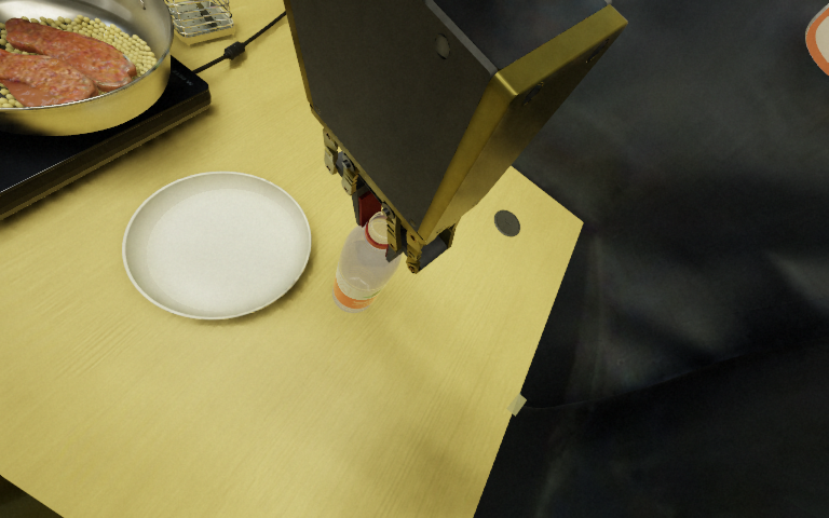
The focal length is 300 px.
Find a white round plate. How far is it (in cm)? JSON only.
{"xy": [239, 242], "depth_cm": 42.2}
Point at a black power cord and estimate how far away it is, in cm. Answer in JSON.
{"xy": [235, 50], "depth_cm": 51.5}
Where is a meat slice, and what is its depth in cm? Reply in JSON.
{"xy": [111, 59], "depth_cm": 38.8}
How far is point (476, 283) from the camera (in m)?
0.53
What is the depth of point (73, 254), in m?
0.36
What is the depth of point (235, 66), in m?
0.54
